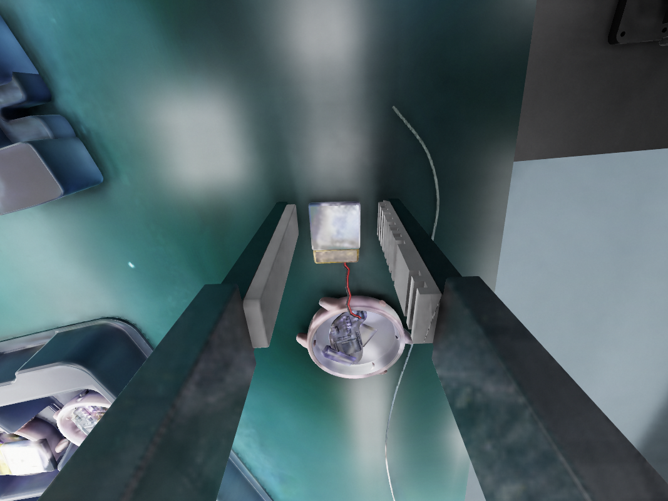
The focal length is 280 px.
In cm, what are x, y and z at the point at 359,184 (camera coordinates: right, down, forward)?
(0.9, -2.4, 10.0)

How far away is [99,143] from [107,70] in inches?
0.90

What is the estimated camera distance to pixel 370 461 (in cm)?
18.5

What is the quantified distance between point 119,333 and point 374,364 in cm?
11.6

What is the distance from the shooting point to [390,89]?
0.283 feet

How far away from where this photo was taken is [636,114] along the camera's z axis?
47.0cm

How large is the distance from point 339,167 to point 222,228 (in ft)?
0.163

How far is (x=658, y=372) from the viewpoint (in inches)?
49.19

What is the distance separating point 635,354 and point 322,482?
5.495 feet

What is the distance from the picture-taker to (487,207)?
0.341 ft

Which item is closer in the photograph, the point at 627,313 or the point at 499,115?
the point at 499,115

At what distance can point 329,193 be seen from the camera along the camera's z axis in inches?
4.00

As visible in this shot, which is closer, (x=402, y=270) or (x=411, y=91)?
(x=402, y=270)

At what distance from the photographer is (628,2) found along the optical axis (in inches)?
15.37

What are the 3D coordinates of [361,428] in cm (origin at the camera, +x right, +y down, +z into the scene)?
(1.7, 10.6, 16.8)

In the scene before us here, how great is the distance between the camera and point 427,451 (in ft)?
0.589

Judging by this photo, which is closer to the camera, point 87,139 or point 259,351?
point 87,139
